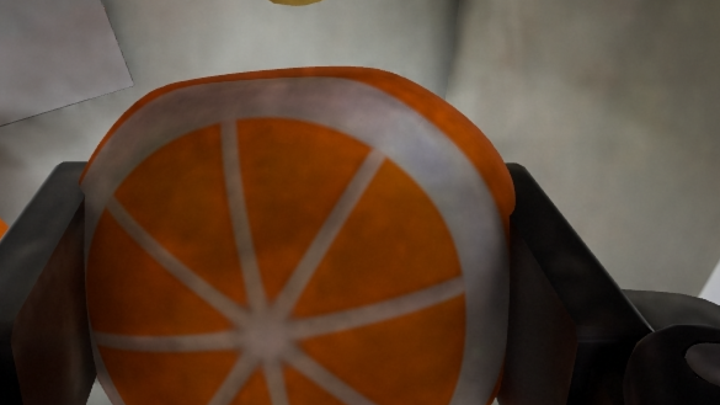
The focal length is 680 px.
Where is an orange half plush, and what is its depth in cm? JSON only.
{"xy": [195, 296], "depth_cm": 7.1}
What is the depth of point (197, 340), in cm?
7.2
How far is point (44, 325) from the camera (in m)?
0.066
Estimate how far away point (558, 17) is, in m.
0.144
